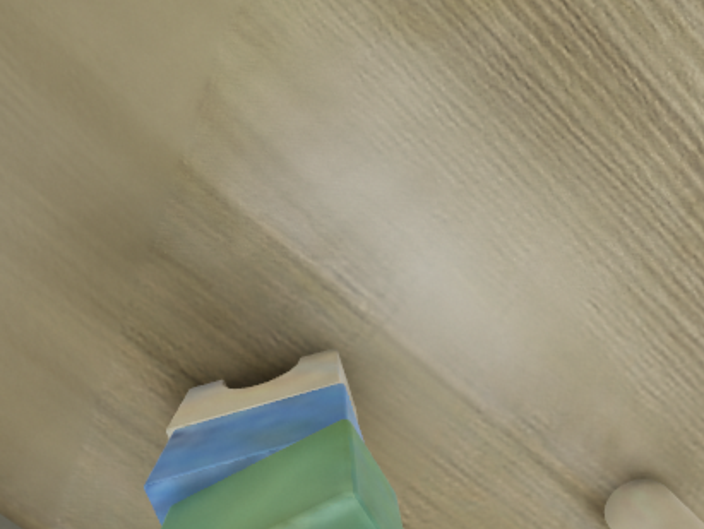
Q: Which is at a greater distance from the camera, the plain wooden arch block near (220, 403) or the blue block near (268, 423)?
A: The plain wooden arch block, it's more distant.
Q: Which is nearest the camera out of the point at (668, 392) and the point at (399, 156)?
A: That's the point at (399, 156).
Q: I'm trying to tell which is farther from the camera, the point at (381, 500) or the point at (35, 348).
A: That's the point at (35, 348).
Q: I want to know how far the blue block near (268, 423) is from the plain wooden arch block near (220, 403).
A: I get 3.1 cm.
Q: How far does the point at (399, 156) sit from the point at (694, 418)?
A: Just about 16.3 cm.
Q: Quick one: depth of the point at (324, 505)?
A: 9.6 cm or so.
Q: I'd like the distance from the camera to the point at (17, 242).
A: I'd estimate 16.4 cm.
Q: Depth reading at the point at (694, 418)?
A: Its depth is about 19.8 cm.
